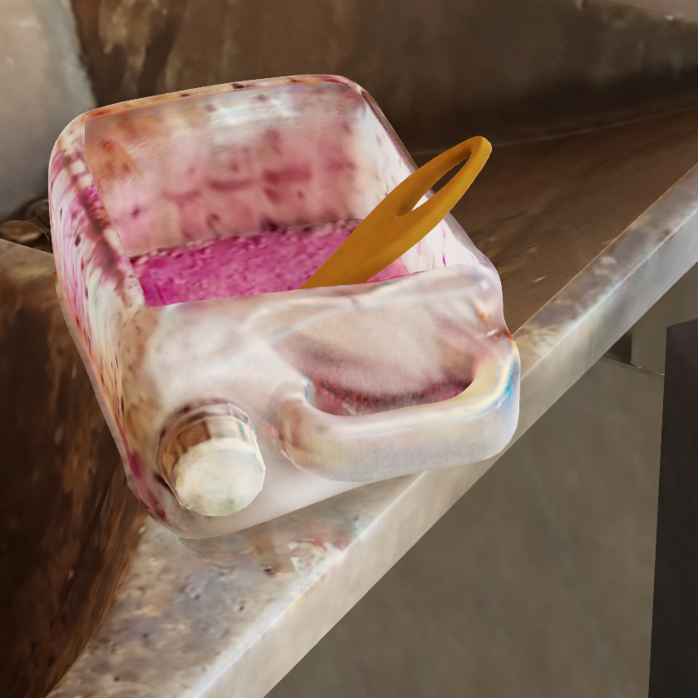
- Depth reading at the spot at column 294, row 397?
- 1.2 meters
- From the camera, how far is the yellow handled paintbrush at column 366, row 243?
- 1.3 meters
- camera to the spot at column 665, row 332 distance pls
- 1.9 meters
- From this vantage point, how far off is the spot at column 509, row 430?
- 1.2 meters
- Estimate how far from the lens the spot at column 575, row 605 is.
- 2.0 meters
